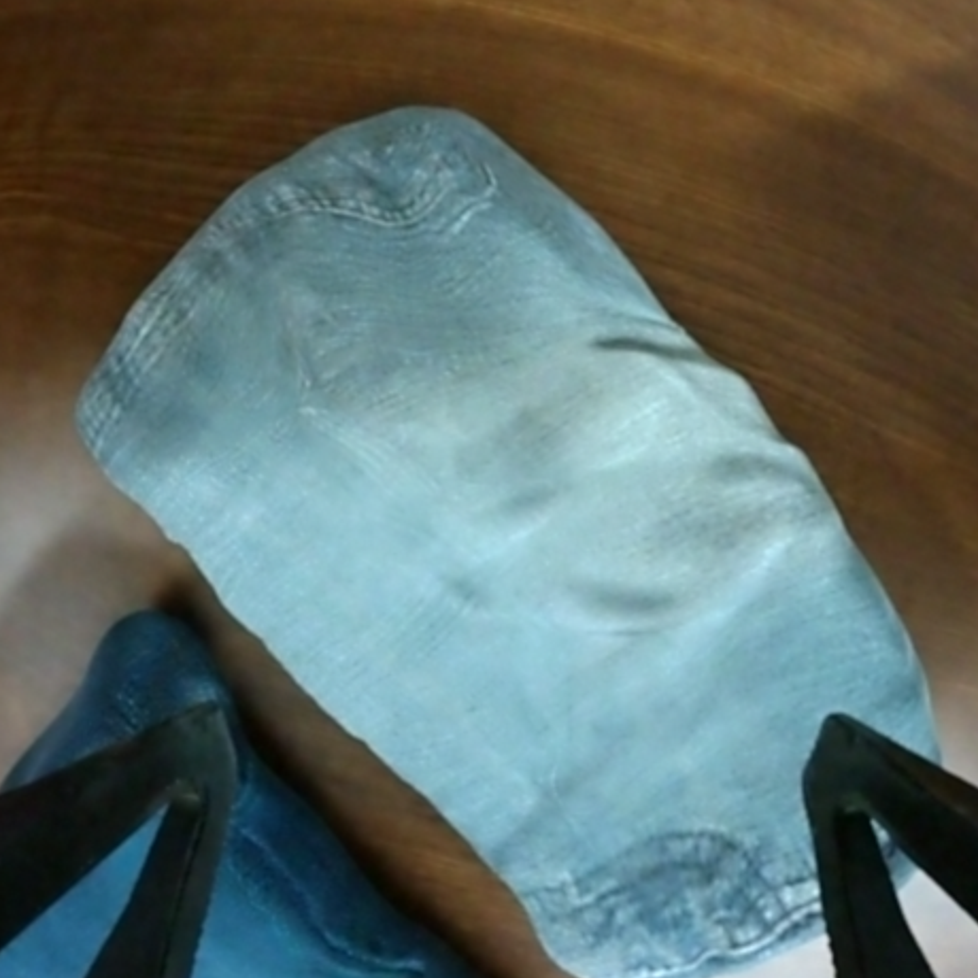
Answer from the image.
### need to line the fingers up with the folded light blue jeans at pixel 594,553, which way, left or right?
1. left
2. right
2

### need to line the fingers up with point 945,83, which way, left or right?
1. right
2. left
1

### How far does the TCP still need to travel forward to reach the level of point 945,83?
1. 0.155 metres
2. 0.630 metres
3. 0.313 metres
4. 0.077 metres
1

